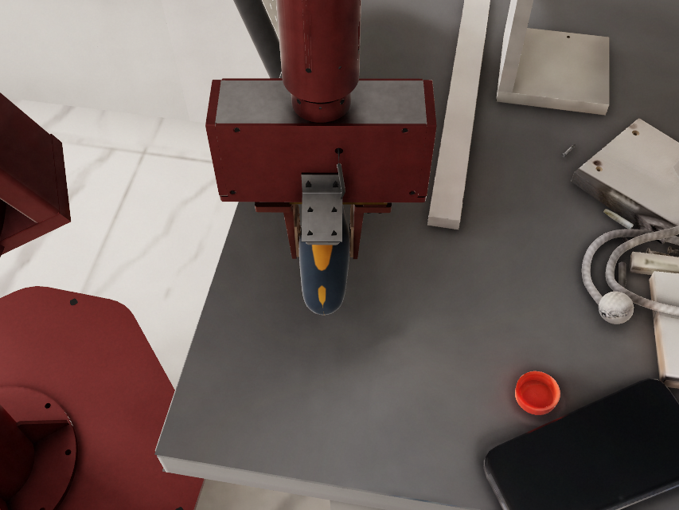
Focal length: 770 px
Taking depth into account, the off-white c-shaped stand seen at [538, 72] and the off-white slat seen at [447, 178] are 18 centimetres apart.
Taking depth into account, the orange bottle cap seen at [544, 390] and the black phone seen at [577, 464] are 7 centimetres apart.
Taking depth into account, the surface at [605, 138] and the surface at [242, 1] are 49 centimetres apart.
